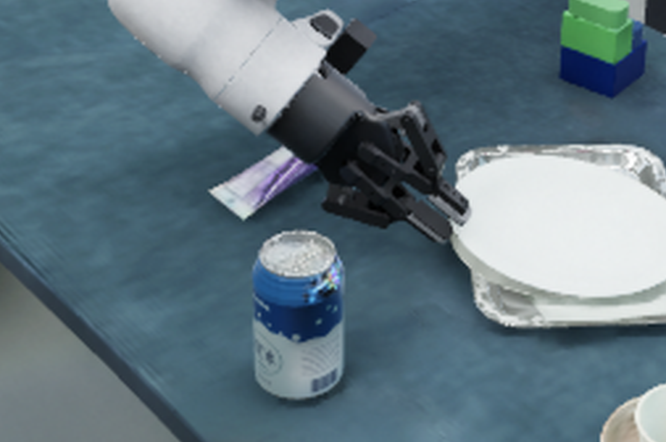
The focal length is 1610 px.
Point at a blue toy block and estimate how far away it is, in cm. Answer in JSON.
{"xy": [617, 77], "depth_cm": 160.2}
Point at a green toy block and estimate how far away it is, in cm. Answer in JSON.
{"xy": [590, 24], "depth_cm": 158.9}
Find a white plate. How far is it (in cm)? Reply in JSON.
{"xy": [556, 238], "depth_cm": 136.1}
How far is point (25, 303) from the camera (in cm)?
252.4
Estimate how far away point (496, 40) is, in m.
1.706
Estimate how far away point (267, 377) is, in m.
1.189
